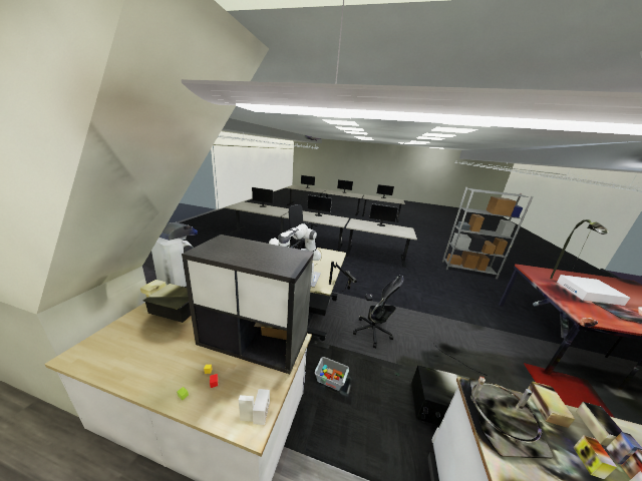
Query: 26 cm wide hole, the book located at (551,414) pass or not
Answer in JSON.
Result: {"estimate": true}
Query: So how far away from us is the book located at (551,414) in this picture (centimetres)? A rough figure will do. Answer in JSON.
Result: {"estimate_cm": 140}
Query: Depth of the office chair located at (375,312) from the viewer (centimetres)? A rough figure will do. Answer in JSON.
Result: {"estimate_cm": 283}
